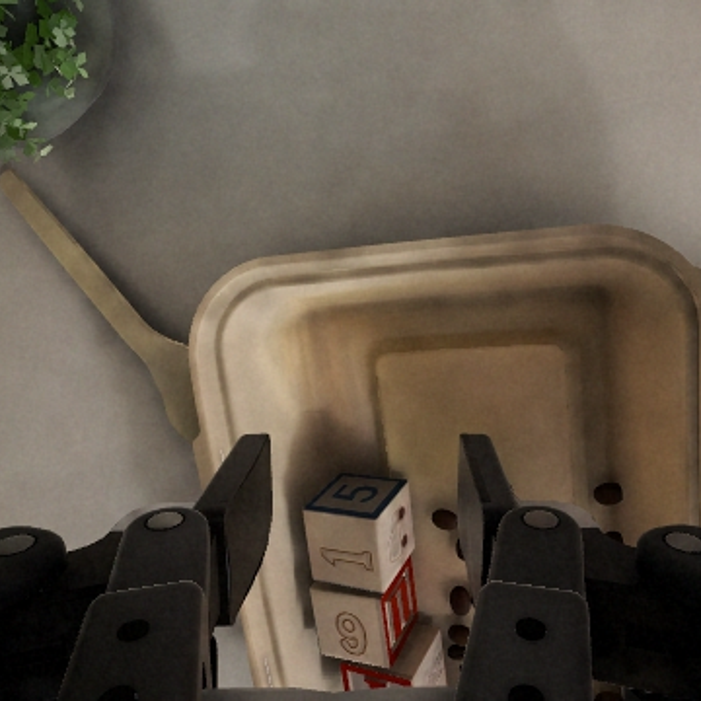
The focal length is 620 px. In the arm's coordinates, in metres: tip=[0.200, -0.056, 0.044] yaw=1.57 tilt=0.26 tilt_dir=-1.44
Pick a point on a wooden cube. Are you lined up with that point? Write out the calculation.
Wooden cube: at (363, 622)
Where the gripper would land: (440, 362)
Offset right in the image ≈ -0.022 m
Offset up in the image ≈ -0.092 m
Image right, in the arm's axes = (cos(yaw), sin(yaw)) = (cos(1.57), sin(1.57)) = (0.001, 1.000)
Image up, in the arm's axes = (-sin(yaw), cos(yaw)) = (-1.000, 0.001)
Move = offset right × image right + offset up × image up = -0.022 × (0.001, 1.000) + (-0.092) × (-1.000, 0.001) = (0.092, -0.022) m
Goal = tip + move = (0.200, -0.056) + (0.092, -0.022) = (0.292, -0.078) m
Length of the move = √(0.092² + (-0.022)²) = 0.095 m
Lined up (within 0.02 m)? 0.095 ≥ 0.02, so no
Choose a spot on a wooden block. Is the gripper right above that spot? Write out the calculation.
Wooden block: at (370, 538)
Where the gripper would land: (440, 362)
Offset right in the image ≈ -0.018 m
Offset up in the image ≈ -0.056 m
Image right, in the arm's axes = (cos(yaw), sin(yaw)) = (cos(1.57), sin(1.57)) = (0.001, 1.000)
Image up, in the arm's axes = (-sin(yaw), cos(yaw)) = (-1.000, 0.001)
Move = offset right × image right + offset up × image up = -0.018 × (0.001, 1.000) + (-0.056) × (-1.000, 0.001) = (0.056, -0.018) m
Goal = tip + move = (0.200, -0.056) + (0.056, -0.018) = (0.256, -0.074) m
Length of the move = √(0.056² + (-0.018)²) = 0.059 m
Lined up (within 0.02 m)? 0.059 ≥ 0.02, so no
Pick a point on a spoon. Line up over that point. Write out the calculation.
Spoon: at (139, 337)
Where the gripper would land: (440, 362)
Offset right in the image ≈ -0.122 m
Offset up in the image ≈ 0.003 m
Image right, in the arm's axes = (cos(yaw), sin(yaw)) = (cos(1.57), sin(1.57)) = (0.001, 1.000)
Image up, in the arm's axes = (-sin(yaw), cos(yaw)) = (-1.000, 0.001)
Move = offset right × image right + offset up × image up = -0.122 × (0.001, 1.000) + 0.003 × (-1.000, 0.001) = (-0.003, -0.122) m
Goal = tip + move = (0.200, -0.056) + (-0.003, -0.122) = (0.197, -0.178) m
Length of the move = √((-0.003)² + (-0.122)²) = 0.122 m
Lined up before moving (within 0.02 m)? 0.122 ≥ 0.02, so no
